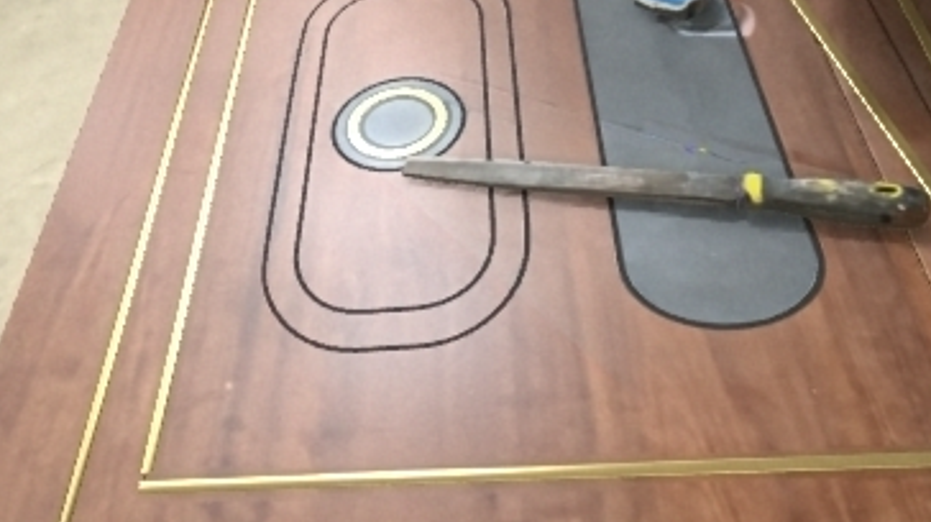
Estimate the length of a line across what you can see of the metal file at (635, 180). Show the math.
Actual size ≈ 38.5 cm
Endpoints: (407, 157), (930, 210)
Apparent size = √((930 - 407)² + (210 - 157)²) = 526 px
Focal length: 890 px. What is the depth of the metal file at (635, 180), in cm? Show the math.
Depth = focal length · actual size / apparent size = 890 · 38.5 / 526 = 65.1 cm
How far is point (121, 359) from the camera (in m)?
0.709
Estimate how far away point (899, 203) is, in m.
0.622
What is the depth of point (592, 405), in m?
0.595
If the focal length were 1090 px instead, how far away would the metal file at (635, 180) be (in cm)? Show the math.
Depth = focal length · actual size / apparent size = 1090 · 38.5 / 526 = 79.8 cm
